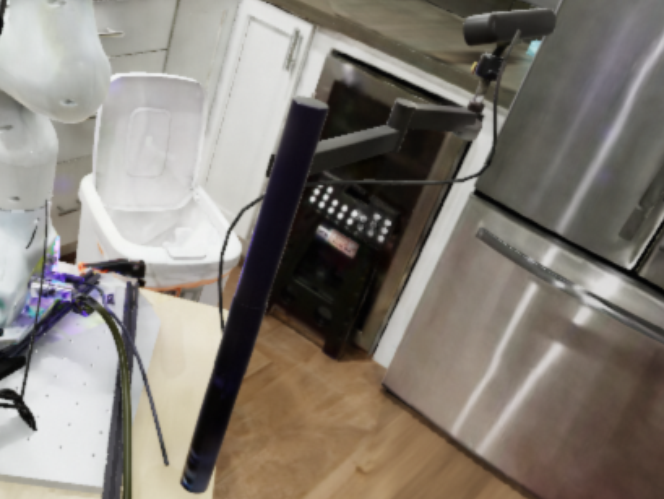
<question>does the camera sit more than 4 feet from the black step stool at 332,295
True or false?</question>
<answer>True</answer>
<question>What distance separates the refrigerator freezer drawer at 530,394 from the black step stool at 332,295? Answer in feet.</question>
<answer>2.1 feet</answer>
<question>What's the range from the camera to the refrigerator freezer drawer at 530,394? Answer in feet.</question>
<answer>7.1 feet</answer>
<question>Is the spot at 169,39 less than 10 feet out from the lens? True or false?</question>
<answer>True</answer>
<question>Please report the distance between the lens and the spot at 445,481. Answer in feet.</question>
<answer>7.3 feet</answer>
<question>how far away is the spot at 500,179 from the camera in this shot
Answer in feet.</question>
<answer>6.8 feet</answer>
<question>Depth estimate for the spot at 124,464, please. Answer in feet.</question>
<answer>2.9 feet</answer>
<question>How far is it from the spot at 444,283 over to the spot at 169,39? Answer in feet.</question>
<answer>3.4 feet</answer>
